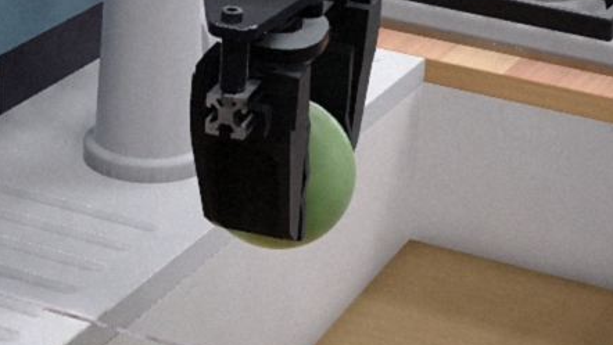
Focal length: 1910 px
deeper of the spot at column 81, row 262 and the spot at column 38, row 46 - the spot at column 38, row 46
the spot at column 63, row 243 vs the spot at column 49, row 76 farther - the spot at column 49, row 76
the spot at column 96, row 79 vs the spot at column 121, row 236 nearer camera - the spot at column 121, row 236
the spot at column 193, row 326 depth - 683 mm
